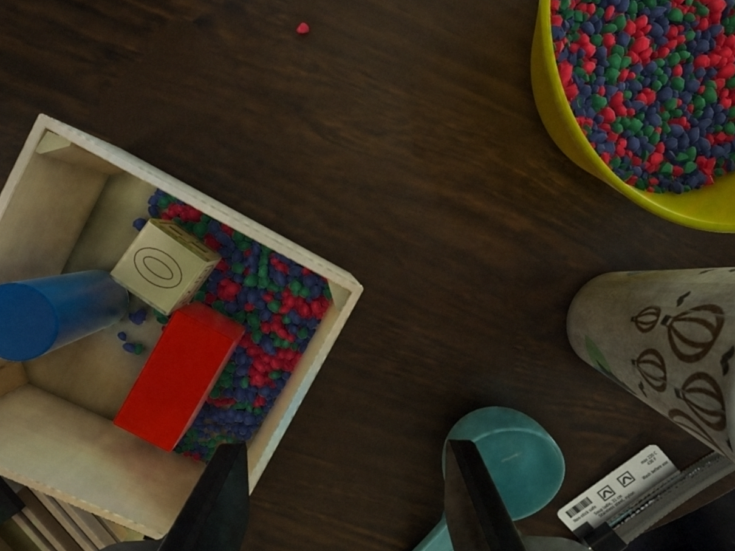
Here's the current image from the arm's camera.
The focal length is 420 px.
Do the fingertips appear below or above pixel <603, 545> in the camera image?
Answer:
above
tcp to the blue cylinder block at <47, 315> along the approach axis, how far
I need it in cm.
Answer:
5.6
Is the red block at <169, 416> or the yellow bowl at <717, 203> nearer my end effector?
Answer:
red block
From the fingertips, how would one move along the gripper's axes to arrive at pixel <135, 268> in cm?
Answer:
left by 9.1; up by 3.8; forward by 8.4
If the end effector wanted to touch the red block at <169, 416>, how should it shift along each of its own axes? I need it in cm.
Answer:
left by 8.0; down by 2.7; forward by 8.0
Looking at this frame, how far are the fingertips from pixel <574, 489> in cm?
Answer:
21.8
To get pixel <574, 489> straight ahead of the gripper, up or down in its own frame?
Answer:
down
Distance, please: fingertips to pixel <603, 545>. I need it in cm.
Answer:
23.2
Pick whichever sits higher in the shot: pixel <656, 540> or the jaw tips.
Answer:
the jaw tips
